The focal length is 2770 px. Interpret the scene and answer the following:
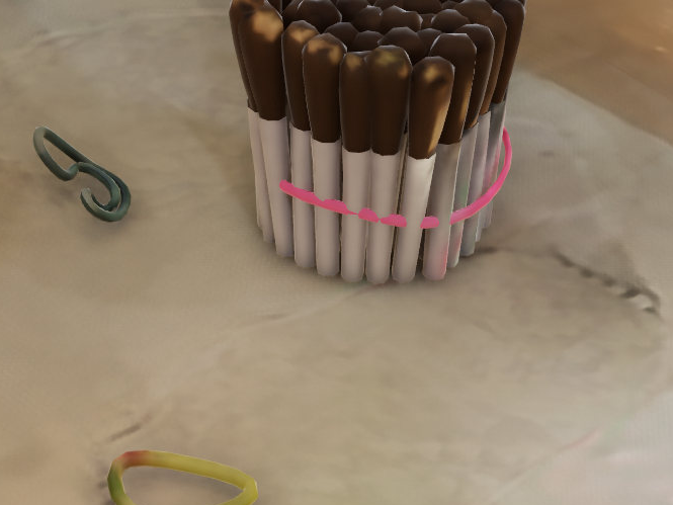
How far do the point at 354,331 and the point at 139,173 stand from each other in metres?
0.069

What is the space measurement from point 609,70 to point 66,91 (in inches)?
4.84

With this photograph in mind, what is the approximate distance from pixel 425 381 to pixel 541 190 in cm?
7.0

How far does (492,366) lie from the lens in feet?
1.779

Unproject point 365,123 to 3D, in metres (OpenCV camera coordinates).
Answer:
(0.006, -0.025, 0.531)

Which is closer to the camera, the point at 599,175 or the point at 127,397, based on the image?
the point at 127,397

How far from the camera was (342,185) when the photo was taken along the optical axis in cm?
55.5

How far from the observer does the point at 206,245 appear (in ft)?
1.873

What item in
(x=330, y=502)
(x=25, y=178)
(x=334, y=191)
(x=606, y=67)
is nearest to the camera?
(x=330, y=502)

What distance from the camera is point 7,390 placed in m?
0.531

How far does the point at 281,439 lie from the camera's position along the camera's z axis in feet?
1.714

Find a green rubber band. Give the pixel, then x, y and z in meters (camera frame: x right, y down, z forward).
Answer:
(88,200), at (-0.050, -0.011, 0.564)

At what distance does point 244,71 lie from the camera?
1.771 feet

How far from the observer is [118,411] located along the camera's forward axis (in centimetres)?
52.7

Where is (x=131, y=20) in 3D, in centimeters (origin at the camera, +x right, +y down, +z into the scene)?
(-4.7, -5.3, 63.9)

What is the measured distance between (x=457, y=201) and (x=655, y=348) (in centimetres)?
4.9

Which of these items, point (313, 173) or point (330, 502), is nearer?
point (330, 502)

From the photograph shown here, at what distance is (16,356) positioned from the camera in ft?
1.770
